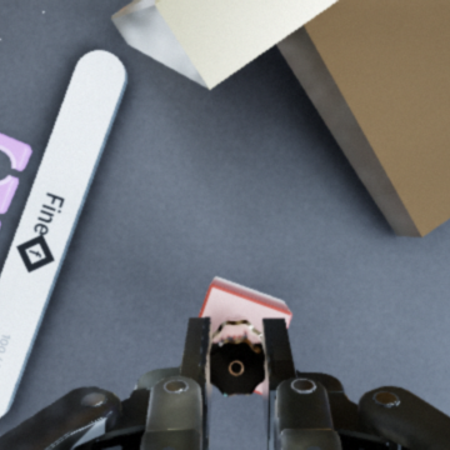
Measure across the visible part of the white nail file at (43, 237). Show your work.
Physical span ≈ 2.4 cm
Edges: (17, 228), (68, 246)
Span in pixels = √((68 − 17)² + (246 − 228)²) = 54 px
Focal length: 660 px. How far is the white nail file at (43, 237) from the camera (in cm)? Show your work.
Distance = focal length × physical span / span in pixels = 660 × 2.4 / 54 = 29.3 cm
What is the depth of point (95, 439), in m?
0.14
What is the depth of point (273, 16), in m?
0.09
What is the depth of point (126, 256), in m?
0.30
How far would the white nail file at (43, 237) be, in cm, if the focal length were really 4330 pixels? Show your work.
Distance = focal length × physical span / span in pixels = 4330 × 2.4 / 54 = 192.4 cm
